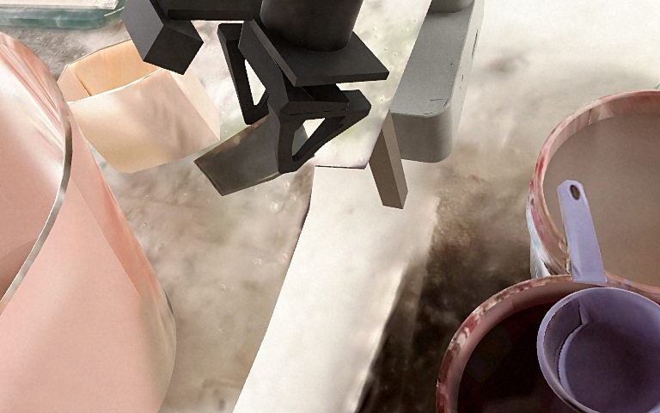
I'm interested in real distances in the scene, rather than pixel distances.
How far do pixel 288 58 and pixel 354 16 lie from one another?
0.159 ft

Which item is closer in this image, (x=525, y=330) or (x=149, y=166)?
(x=149, y=166)

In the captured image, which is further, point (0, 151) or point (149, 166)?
point (149, 166)

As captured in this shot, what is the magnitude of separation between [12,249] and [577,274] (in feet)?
1.894

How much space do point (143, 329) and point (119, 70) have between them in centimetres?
23.8

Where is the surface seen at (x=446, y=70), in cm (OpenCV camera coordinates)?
(24.3, -28.2, 108.2)

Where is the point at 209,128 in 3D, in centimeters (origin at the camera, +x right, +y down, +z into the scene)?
(-10.2, -6.6, 44.1)

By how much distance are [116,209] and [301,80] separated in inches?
4.84

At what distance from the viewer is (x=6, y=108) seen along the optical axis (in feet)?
1.020

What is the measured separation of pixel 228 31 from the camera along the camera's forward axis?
0.344 m

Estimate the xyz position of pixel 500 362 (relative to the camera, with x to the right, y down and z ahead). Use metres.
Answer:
(0.236, 0.215, 0.718)

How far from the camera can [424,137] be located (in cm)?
111.5

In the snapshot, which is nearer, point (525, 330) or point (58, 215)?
point (58, 215)

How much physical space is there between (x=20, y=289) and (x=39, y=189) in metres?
0.199

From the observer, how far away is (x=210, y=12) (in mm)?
272

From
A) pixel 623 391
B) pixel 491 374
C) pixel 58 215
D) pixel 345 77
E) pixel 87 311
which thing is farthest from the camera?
pixel 491 374

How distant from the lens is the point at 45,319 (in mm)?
218

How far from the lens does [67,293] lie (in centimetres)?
22.6

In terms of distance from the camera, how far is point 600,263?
0.607m

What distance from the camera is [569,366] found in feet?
2.062

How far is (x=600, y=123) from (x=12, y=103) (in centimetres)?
82.8

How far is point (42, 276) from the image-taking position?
0.679 feet

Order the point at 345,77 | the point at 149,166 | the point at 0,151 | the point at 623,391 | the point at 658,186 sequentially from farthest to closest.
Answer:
the point at 658,186, the point at 623,391, the point at 149,166, the point at 0,151, the point at 345,77
